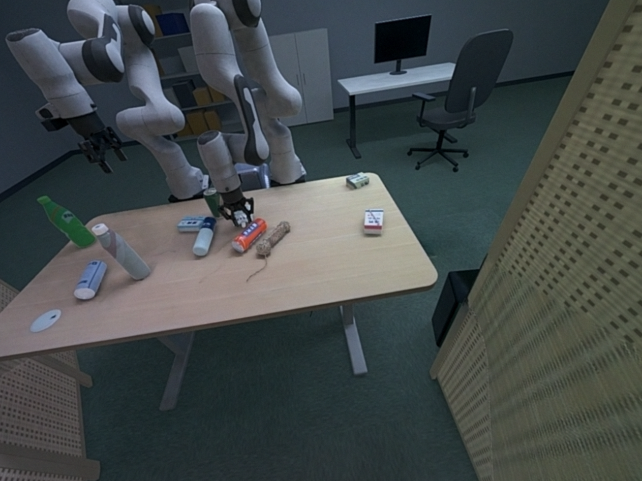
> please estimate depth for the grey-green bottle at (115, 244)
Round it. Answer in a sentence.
The photo places the grey-green bottle at (115, 244) at a depth of 74cm.
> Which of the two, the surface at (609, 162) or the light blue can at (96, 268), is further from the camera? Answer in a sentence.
Depth comparison of the surface at (609, 162) and the light blue can at (96, 268): the farther is the light blue can at (96, 268).
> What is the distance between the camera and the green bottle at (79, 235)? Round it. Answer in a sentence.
From where the picture was taken, the green bottle at (79, 235) is about 97cm away.
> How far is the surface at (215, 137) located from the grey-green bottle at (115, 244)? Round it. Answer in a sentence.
distance from the surface at (215, 137) to the grey-green bottle at (115, 244) is roughly 44cm
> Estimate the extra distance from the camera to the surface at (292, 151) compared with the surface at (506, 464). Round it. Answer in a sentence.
Subtracting the depth of the surface at (506, 464) from that of the surface at (292, 151) gives 44cm.
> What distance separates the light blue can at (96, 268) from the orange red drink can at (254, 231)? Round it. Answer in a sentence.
Taking depth into account, the light blue can at (96, 268) and the orange red drink can at (254, 231) are 54cm apart.
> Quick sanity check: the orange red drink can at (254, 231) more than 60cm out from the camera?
Yes
